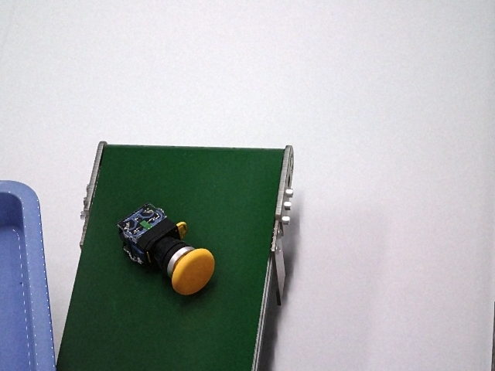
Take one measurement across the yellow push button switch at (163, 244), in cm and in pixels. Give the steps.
Real size ≈ 8.1 cm
Opposite edges: (125, 217), (210, 278)
Apparent size = √((210 − 125)² + (278 − 217)²) = 105 px
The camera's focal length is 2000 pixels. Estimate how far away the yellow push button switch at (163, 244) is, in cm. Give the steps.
Distance = focal length × real size ÷ apparent size = 2000 × 8.1 ÷ 105 = 154.3 cm
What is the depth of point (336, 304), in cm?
155.0
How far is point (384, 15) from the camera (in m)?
1.759
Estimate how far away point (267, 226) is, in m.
1.517
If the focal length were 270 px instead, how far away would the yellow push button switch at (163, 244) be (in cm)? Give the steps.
Distance = focal length × real size ÷ apparent size = 270 × 8.1 ÷ 105 = 20.8 cm
